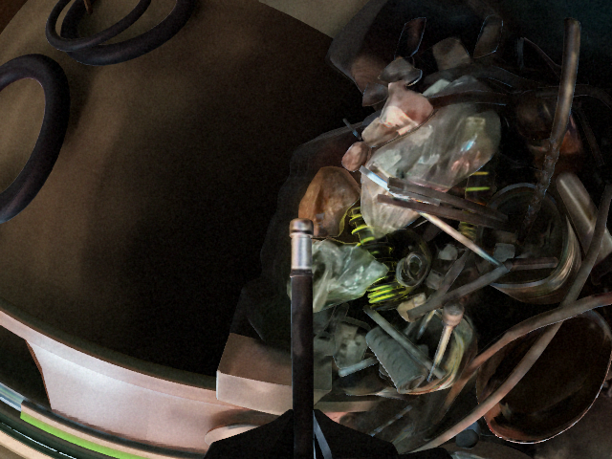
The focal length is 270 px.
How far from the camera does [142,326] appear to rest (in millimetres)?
619

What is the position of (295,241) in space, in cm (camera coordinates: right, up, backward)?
(-0.5, -0.6, -14.2)

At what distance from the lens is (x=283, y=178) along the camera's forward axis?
79.5 centimetres

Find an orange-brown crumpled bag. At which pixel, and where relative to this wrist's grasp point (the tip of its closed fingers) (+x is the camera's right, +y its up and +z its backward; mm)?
(325, 187), offset (33, 171, -312)

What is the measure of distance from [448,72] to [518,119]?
6.39 inches

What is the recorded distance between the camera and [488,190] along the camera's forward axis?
0.331m

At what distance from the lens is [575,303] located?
0.189 metres

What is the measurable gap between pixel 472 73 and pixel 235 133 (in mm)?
629

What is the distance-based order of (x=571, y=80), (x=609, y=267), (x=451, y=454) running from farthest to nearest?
(x=451, y=454) > (x=609, y=267) > (x=571, y=80)

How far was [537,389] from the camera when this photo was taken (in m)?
0.230

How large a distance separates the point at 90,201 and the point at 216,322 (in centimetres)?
49.6

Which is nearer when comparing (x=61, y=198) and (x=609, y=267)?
(x=609, y=267)

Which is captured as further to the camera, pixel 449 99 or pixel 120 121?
pixel 120 121

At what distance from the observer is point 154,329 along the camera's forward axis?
634mm

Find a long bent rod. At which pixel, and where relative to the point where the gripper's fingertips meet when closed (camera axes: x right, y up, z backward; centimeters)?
(539, 345), offset (27.1, -3.1, -8.5)

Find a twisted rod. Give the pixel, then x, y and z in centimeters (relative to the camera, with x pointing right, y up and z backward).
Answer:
[568, 75], at (21.3, 12.5, -11.7)

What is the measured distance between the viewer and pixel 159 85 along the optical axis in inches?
25.03

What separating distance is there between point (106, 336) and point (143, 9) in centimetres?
93.8

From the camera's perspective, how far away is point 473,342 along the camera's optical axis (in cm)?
33.2

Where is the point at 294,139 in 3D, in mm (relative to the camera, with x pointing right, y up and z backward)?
(-37, 282, -809)
